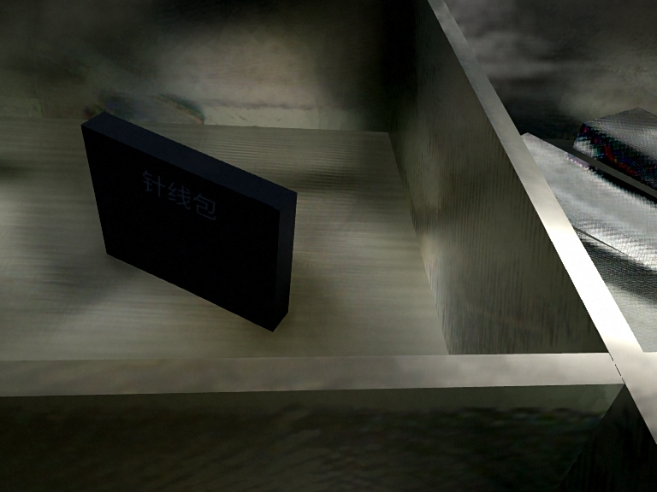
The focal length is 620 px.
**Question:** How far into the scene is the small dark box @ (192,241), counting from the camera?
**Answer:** About 20.4 centimetres.

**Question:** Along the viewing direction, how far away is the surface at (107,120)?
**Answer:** About 20.1 centimetres.

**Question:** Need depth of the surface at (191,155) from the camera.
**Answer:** About 19.3 centimetres.

